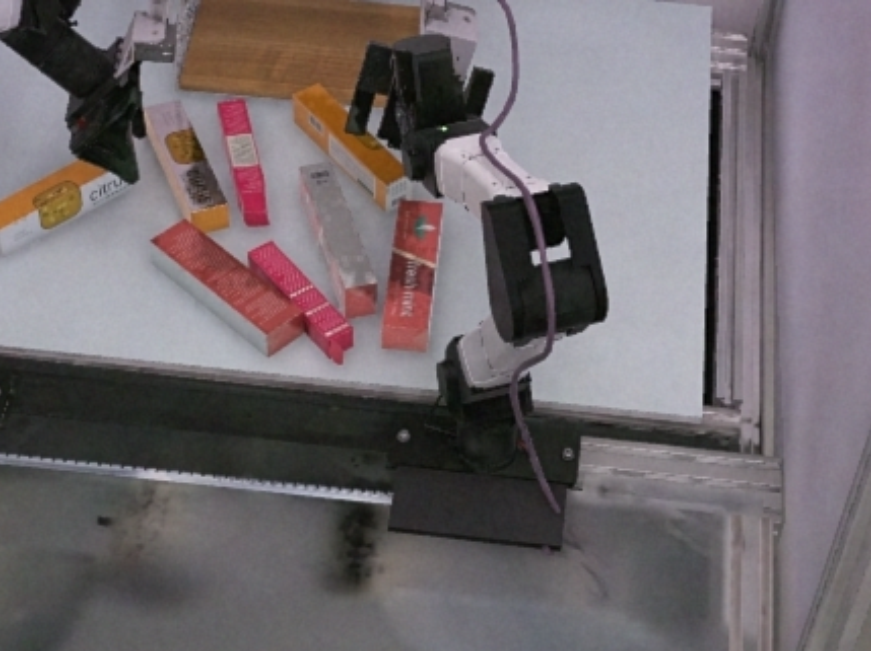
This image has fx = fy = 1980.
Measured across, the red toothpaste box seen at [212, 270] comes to 0.2 ft.
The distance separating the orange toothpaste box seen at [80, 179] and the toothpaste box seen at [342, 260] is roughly 1.1 ft.
